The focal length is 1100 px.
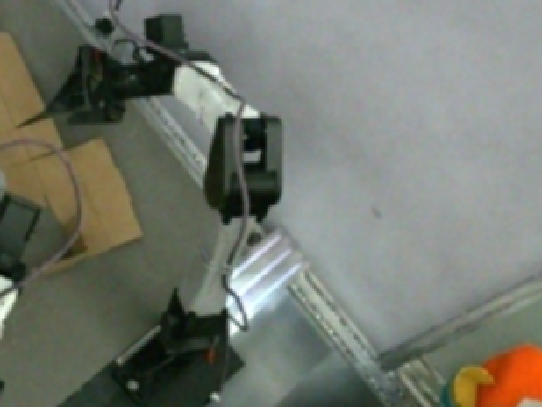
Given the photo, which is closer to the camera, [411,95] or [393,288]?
[411,95]

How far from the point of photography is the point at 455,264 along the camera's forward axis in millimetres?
1702

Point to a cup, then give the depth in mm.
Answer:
[458, 400], 1946 mm

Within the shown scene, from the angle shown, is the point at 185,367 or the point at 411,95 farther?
the point at 185,367

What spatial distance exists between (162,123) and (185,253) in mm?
263

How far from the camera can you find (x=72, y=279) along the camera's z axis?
173.8cm

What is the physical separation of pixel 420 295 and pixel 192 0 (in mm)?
608

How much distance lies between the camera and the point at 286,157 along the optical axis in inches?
72.24

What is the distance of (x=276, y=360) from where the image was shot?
184.8 cm

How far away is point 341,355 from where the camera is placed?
1907mm

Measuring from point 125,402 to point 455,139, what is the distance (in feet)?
2.09

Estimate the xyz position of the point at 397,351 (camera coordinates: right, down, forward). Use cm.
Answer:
(21.4, 25.0, 187.1)

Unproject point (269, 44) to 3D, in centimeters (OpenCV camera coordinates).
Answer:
(-0.3, -24.9, 171.4)

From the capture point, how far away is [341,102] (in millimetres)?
1676

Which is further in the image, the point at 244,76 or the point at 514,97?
the point at 244,76

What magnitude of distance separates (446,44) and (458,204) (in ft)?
0.88

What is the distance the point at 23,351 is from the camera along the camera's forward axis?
1.66 meters

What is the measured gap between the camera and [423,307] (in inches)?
71.24
